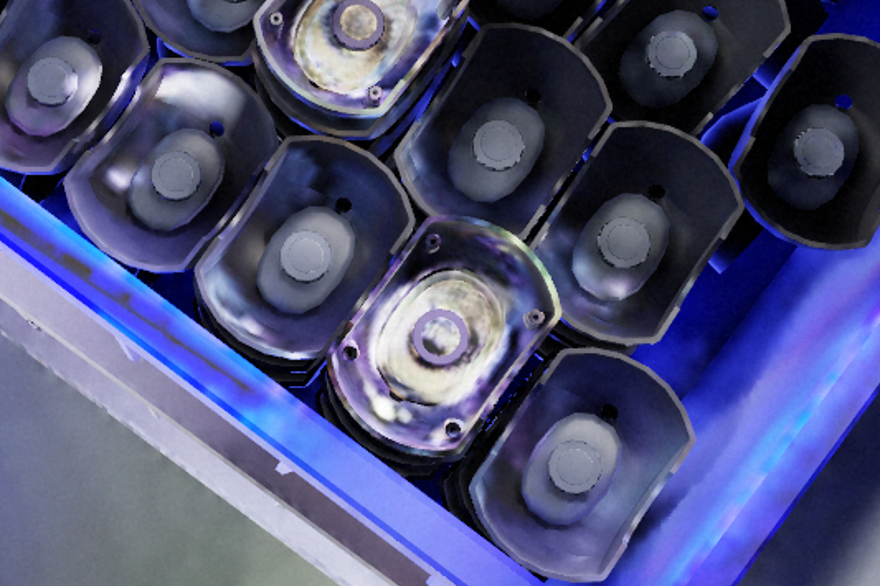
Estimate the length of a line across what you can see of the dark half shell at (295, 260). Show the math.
Physical span ≈ 8.5 cm
Opposite edges: (239, 341), (371, 155)
Span in the image = √((371 - 239)² + (341 - 155)²) = 228 px
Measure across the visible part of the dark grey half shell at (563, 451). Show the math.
Physical span ≈ 5.9 cm
Opposite edges: (512, 417), (648, 508)
Span in the image = √((648 - 512)² + (508 - 417)²) = 164 px
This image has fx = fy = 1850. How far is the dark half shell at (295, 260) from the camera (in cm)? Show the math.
Distance from the camera = focal length × physical span / span in the image = 1850 × 8.5 / 228 = 69.0 cm
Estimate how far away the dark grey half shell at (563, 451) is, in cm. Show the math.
Distance from the camera = focal length × physical span / span in the image = 1850 × 5.9 / 164 = 66.6 cm
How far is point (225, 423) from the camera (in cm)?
79.8
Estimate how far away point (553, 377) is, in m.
0.691
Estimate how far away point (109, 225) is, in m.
0.728
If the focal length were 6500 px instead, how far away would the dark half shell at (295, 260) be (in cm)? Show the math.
Distance from the camera = focal length × physical span / span in the image = 6500 × 8.5 / 228 = 242.3 cm
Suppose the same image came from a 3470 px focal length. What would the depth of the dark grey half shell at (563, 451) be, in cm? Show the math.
Distance from the camera = focal length × physical span / span in the image = 3470 × 5.9 / 164 = 124.8 cm
